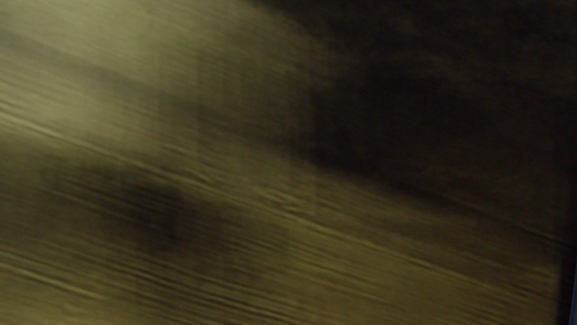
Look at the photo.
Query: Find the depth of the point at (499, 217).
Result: 18.7 centimetres
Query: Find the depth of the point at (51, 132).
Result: 15.8 centimetres
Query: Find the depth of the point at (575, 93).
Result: 18.7 centimetres
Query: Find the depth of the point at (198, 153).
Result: 16.7 centimetres
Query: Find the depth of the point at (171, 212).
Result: 16.8 centimetres
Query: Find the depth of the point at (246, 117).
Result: 16.8 centimetres
